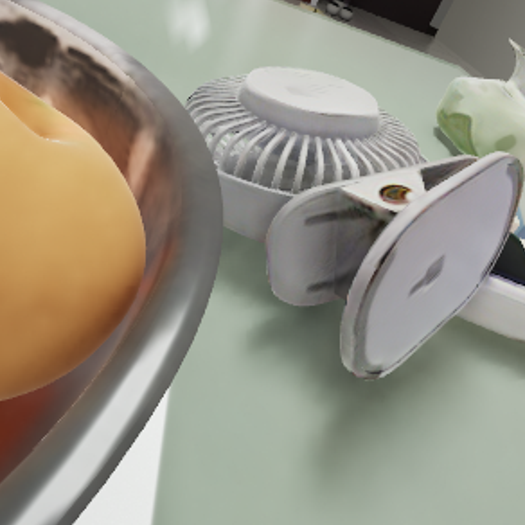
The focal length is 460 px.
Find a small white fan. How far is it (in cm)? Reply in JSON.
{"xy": [317, 198], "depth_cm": 18.4}
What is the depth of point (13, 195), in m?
0.07
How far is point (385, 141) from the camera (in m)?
0.25
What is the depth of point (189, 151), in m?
0.13
